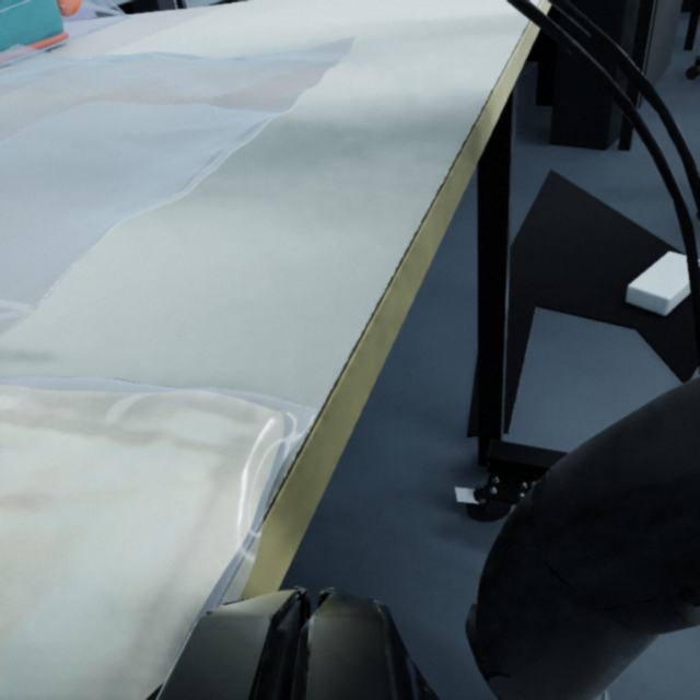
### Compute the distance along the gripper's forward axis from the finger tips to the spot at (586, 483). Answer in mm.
about 228 mm

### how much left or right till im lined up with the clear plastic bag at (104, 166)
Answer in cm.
9 cm left

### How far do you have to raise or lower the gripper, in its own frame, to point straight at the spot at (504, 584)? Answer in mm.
140 mm down

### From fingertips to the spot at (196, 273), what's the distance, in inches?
about 5 in

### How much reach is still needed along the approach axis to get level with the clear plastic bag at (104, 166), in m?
about 0.16 m

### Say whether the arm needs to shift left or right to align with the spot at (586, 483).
right

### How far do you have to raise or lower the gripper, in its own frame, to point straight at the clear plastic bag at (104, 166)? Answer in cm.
10 cm up

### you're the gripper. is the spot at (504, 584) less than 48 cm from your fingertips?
yes

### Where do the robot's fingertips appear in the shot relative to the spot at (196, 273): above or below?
below

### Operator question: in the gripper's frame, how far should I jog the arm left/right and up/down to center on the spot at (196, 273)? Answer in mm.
44 mm left, then 53 mm up

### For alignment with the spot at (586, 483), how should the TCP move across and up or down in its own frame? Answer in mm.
134 mm right, then 53 mm down

